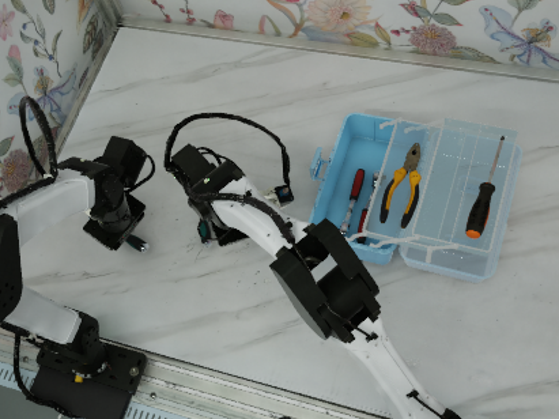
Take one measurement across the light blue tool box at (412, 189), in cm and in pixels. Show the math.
Real size ≈ 35.4 cm
Endpoints: (309, 169), (510, 208)
Size in the image = √((510 − 309)² + (208 − 169)²) = 205 px
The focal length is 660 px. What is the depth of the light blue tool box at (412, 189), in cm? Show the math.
Distance = focal length × real size ÷ size in the image = 660 × 35.4 ÷ 205 = 114.0 cm
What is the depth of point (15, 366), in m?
1.177
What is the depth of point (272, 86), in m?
1.367
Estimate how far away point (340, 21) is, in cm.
134.6
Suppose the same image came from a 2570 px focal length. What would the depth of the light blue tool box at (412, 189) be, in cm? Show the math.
Distance = focal length × real size ÷ size in the image = 2570 × 35.4 ÷ 205 = 443.8 cm
